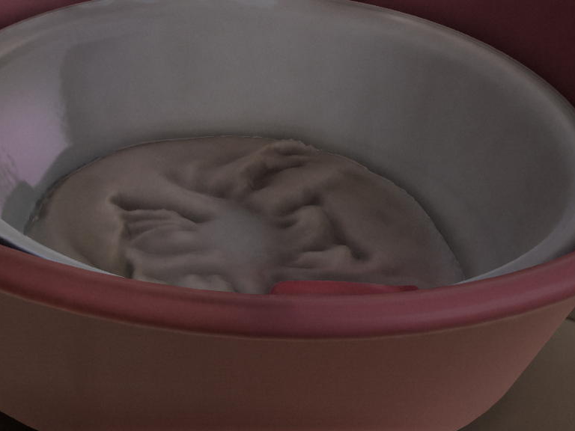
Comparing how far pixel column 256, row 355 and pixel column 231, row 170 are from the camera, the farther is pixel column 231, row 170.
Pixel column 273, row 416 sits 86.5 cm from the camera.
Measured from the camera, pixel column 275, row 84 is 116.2 cm away.
